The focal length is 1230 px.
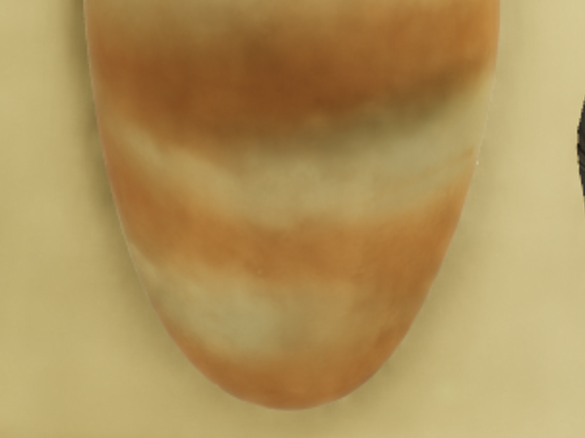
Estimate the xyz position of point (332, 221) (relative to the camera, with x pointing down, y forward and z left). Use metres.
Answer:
(0.000, 0.177, -0.006)

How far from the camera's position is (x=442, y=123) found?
0.173m

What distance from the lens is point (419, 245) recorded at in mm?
186

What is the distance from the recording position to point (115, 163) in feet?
0.611

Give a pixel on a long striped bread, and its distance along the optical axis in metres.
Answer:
(334, 26), 0.162 metres

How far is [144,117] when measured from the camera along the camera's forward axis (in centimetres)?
17.5

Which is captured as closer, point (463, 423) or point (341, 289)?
point (341, 289)

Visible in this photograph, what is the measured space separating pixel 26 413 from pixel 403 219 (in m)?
0.088

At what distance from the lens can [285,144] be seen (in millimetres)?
169

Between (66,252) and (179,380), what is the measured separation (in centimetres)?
3.2

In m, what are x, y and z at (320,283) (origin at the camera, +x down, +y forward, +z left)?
(0.010, 0.183, -0.004)

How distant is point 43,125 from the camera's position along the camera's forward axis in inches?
8.05

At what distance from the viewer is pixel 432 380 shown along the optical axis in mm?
223

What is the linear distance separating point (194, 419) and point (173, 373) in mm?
11

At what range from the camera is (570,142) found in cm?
20.4

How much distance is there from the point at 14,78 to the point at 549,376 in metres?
0.108
